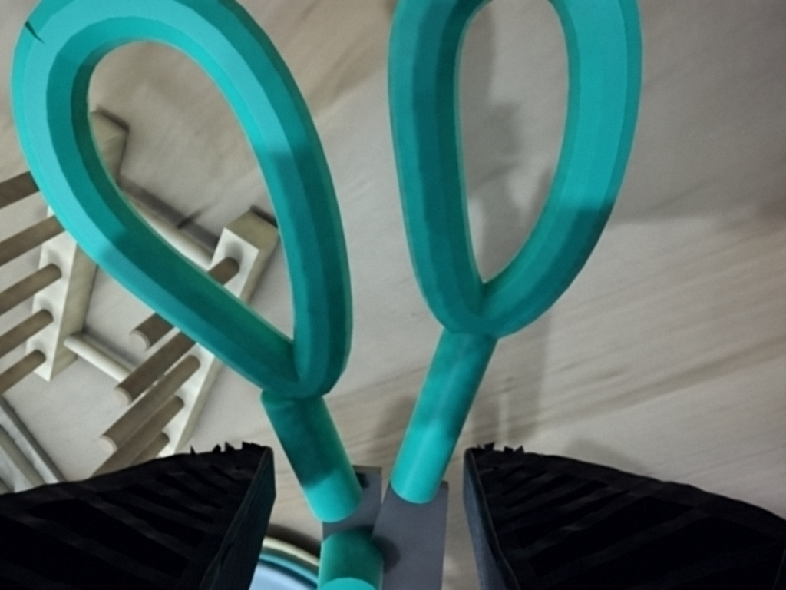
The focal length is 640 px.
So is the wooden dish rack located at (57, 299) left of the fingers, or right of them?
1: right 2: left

2: left

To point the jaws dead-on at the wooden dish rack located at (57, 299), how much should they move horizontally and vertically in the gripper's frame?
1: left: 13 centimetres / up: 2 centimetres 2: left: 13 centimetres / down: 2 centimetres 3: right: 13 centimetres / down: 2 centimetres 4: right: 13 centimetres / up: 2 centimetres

2: left: 13 centimetres / down: 2 centimetres

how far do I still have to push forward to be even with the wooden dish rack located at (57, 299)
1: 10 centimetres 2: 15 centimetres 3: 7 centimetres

2: 15 centimetres

